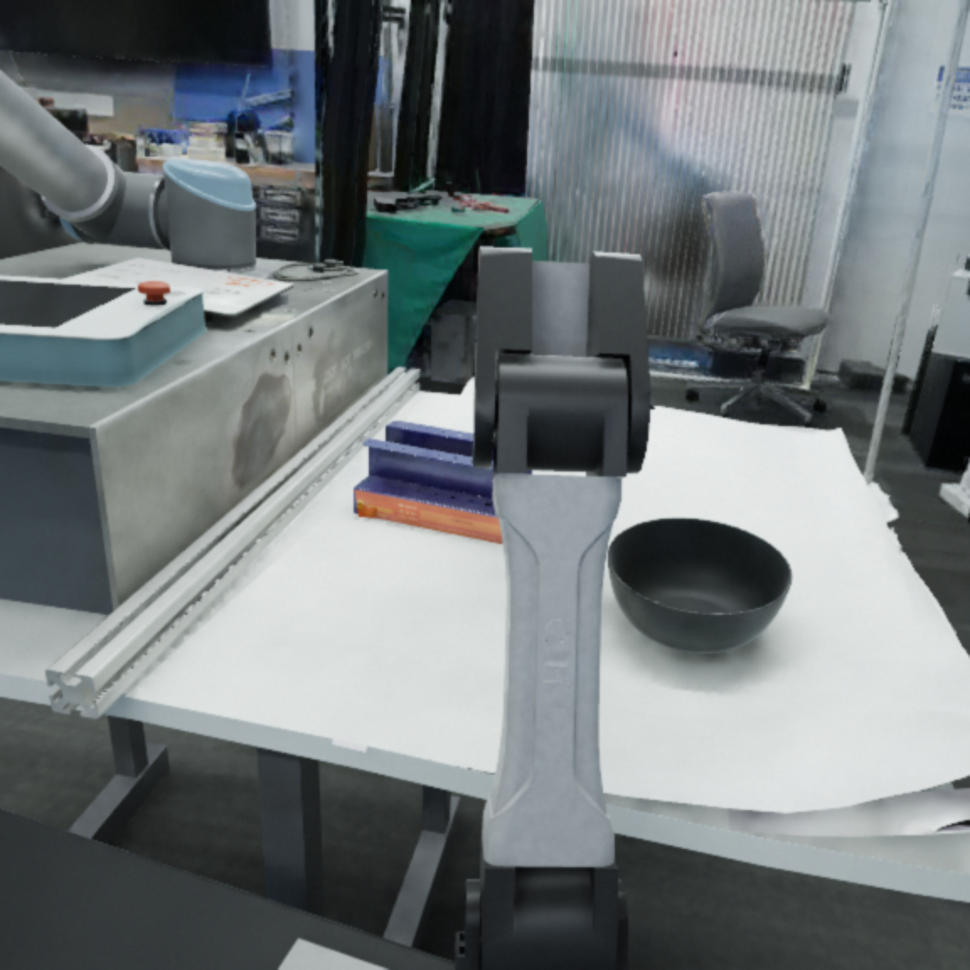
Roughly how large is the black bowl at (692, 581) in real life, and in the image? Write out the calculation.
Real span ≈ 16.6 cm
Edges: (611, 585), (791, 585)
Apparent span = 791 − 611 = 180 px
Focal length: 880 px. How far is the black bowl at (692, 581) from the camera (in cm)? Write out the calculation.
Depth = focal length × real span ÷ apparent span = 880 × 16.6 ÷ 180 = 81.2 cm
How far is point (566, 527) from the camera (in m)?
0.443
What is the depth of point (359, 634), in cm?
80.1
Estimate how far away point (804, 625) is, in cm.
83.1
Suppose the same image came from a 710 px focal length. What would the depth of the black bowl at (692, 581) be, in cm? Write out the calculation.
Depth = focal length × real span ÷ apparent span = 710 × 16.6 ÷ 180 = 65.5 cm
